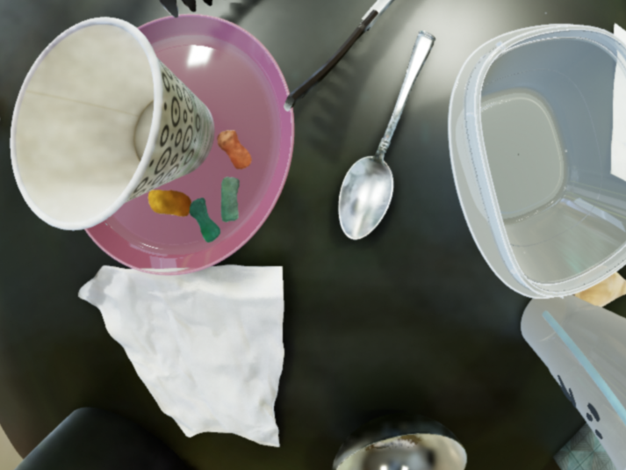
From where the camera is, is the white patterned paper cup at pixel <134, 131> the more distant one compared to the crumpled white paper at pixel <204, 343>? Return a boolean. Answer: false
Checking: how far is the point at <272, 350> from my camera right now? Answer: Around 23.6 centimeters.
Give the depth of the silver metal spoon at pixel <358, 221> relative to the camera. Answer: Estimated at 21.9 centimeters.
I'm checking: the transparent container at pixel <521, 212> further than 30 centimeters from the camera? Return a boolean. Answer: false
